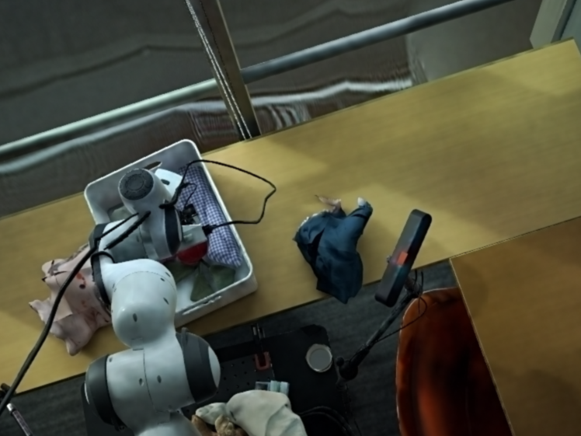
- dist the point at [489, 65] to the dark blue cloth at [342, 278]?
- 0.70m.
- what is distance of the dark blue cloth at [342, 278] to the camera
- 2.08m.
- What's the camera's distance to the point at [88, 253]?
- 1.67m.
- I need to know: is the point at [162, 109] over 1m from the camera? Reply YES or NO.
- YES.
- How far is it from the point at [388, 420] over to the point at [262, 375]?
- 0.83m.
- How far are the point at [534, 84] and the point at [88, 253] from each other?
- 1.23m.
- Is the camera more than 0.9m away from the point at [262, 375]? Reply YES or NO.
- YES.
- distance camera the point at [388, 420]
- 2.80m.
